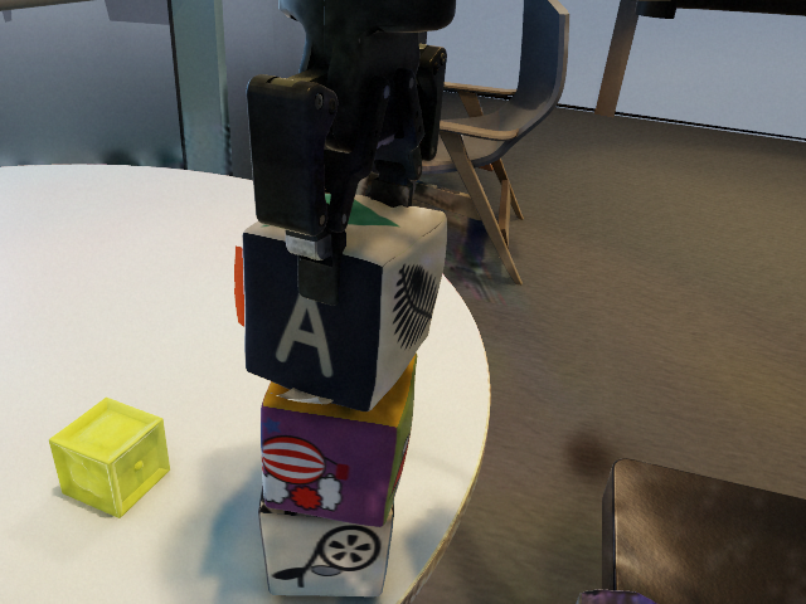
Looking at the picture, what's the actual width of the yellow-green block?
0.08 metres
Which is further off, the armchair or the yellow-green block?
the armchair
